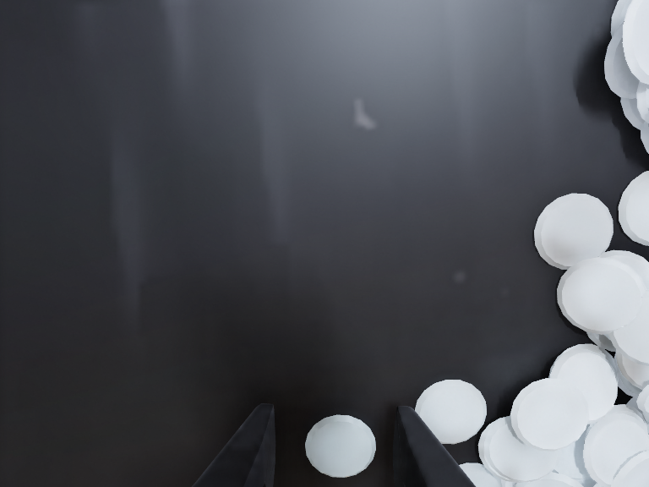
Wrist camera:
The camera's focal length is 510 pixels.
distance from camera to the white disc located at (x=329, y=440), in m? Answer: Depth: 0.114 m.
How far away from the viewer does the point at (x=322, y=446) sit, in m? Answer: 0.114 m.
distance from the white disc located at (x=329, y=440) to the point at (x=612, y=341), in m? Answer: ~0.062 m
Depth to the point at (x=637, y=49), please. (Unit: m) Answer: Maybe 0.084 m.
